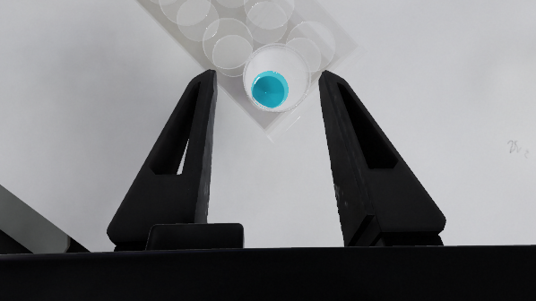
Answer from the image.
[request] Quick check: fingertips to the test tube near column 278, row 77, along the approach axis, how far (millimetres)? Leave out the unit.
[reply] 65
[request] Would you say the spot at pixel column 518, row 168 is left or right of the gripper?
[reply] right
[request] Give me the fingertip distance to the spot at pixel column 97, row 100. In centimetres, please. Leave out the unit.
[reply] 19
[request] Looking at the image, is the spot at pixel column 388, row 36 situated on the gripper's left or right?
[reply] right
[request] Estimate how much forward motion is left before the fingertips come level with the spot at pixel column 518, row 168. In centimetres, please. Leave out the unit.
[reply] 5
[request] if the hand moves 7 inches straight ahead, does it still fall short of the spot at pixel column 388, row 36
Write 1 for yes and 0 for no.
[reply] 0
